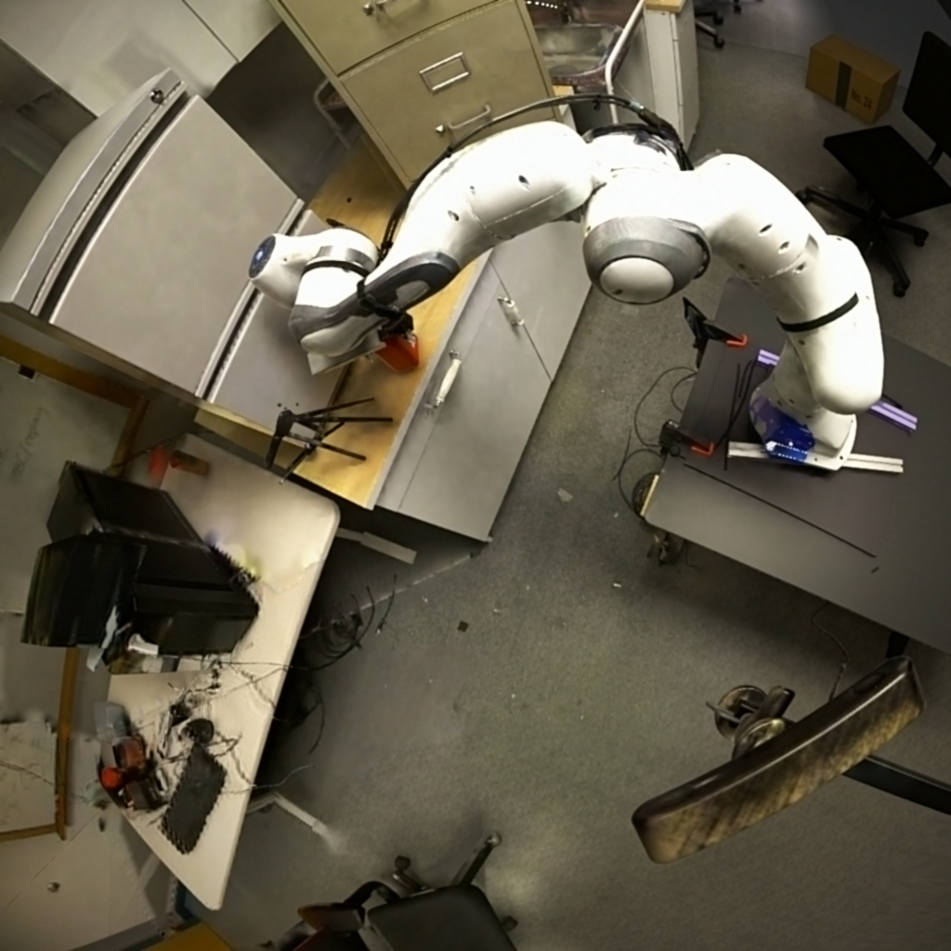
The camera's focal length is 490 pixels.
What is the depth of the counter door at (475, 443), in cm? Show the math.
True size ≈ 60.5 cm
Edge pixels: (441, 526), (524, 327)
Apparent size = √((524 − 441)² + (526 − 327)²) = 216 px
Distance = focal length × true size ÷ apparent size = 490 × 60.5 ÷ 216 = 137.2 cm
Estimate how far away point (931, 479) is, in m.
0.705
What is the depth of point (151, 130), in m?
0.453
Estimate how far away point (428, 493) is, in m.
1.190
